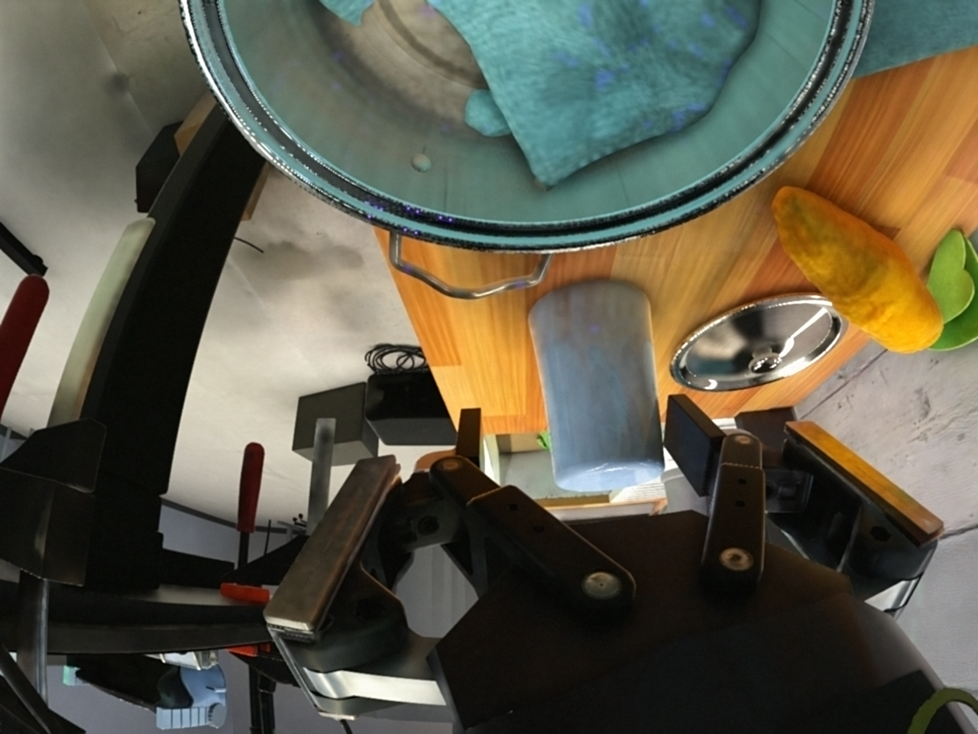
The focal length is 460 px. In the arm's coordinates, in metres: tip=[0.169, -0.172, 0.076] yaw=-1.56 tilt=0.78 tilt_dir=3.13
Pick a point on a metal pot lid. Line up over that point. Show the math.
Metal pot lid: pixel (719, 362)
Where the gripper would land: (564, 325)
Gap right in the image ≈ 0.085 m
Gap up in the image ≈ -0.033 m
Image right, in the arm's axes = (cos(yaw), sin(yaw)) = (cos(-1.56), sin(-1.56)) = (0.011, -1.000)
Image up, in the arm's axes = (-sin(yaw), cos(yaw)) = (1.000, 0.011)
Move = gap right * image right + gap up * image up = 0.085 * (0.011, -1.000) + (-0.033) * (1.000, 0.011) = (-0.032, -0.085) m
New position = tip + move = (0.169, -0.172) + (-0.032, -0.085) = (0.137, -0.257) m
Distance to move = sqrt((-0.032)^2 + (-0.085)^2) = 0.091 m
Already lined up (within 0.02 m)? 0.091 >= 0.02, so no
